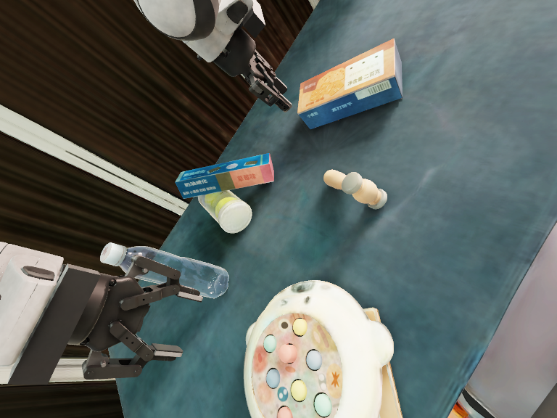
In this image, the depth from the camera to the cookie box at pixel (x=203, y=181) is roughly 576 mm.
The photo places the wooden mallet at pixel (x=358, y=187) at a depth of 381 mm.
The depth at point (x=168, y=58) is 880 mm.
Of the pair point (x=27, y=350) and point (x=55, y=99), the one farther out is point (x=55, y=99).
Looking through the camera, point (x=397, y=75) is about 465 mm away.
